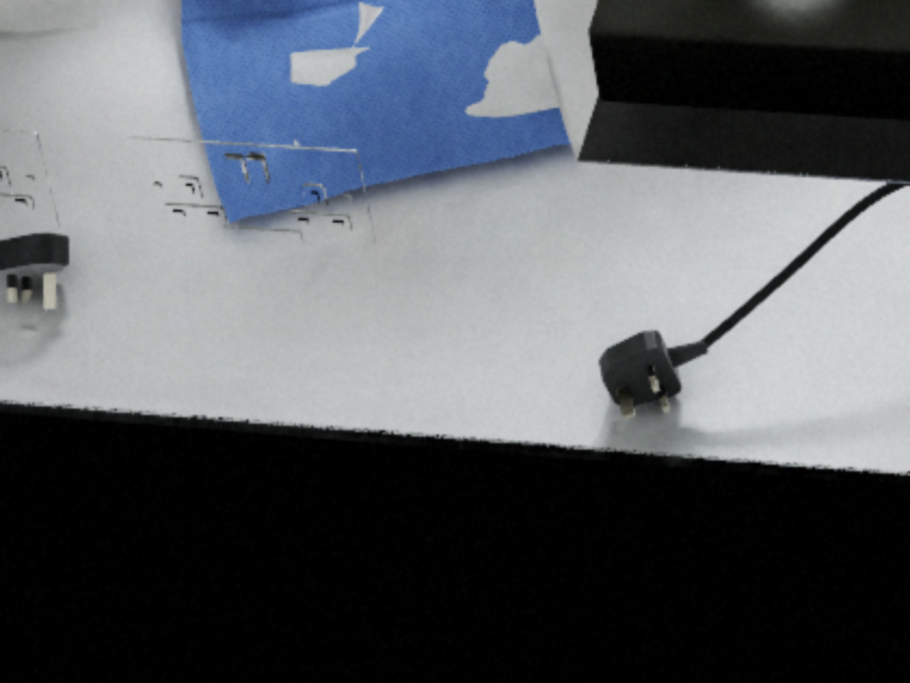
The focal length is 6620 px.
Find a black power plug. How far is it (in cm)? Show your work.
Position in the image: (50, 260)
Edge pixels: (13, 302), (25, 235)
Span in pixels = sqrt((25 - 13)^2 + (302 - 235)^2) = 68 px
Real span ≈ 4.5 cm
Distance = focal length * real span / span in pixels = 6620 * 4.5 / 68 = 438.1 cm
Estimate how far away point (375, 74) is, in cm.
440.2
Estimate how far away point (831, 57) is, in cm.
385.1
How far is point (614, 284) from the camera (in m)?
4.240
